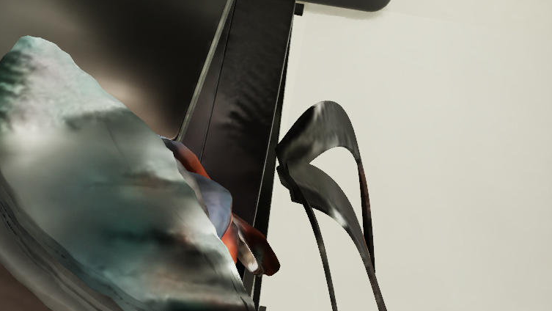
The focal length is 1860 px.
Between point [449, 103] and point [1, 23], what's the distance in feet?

2.4

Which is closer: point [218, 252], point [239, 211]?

point [218, 252]

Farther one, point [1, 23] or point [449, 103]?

point [449, 103]

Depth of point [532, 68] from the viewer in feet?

6.6

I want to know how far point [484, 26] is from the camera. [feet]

6.7

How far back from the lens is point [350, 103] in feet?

6.4

